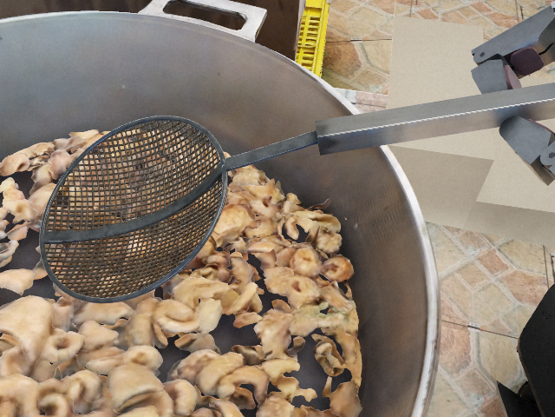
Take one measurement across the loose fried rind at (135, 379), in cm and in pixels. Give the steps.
Actual size ≈ 3.6 cm
Opposite edges: (109, 391), (153, 372)
Size in pixels = sqrt((153 - 109)^2 + (391 - 372)^2) = 48 px
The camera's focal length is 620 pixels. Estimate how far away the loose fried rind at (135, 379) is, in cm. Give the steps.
Distance from the camera = focal length * actual size / size in pixels = 620 * 3.6 / 48 = 46.5 cm
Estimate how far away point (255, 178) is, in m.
0.664
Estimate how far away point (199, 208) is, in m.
0.554
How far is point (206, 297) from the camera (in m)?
0.545
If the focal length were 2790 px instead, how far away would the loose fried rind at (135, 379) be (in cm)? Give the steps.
Distance from the camera = focal length * actual size / size in pixels = 2790 * 3.6 / 48 = 209.2 cm
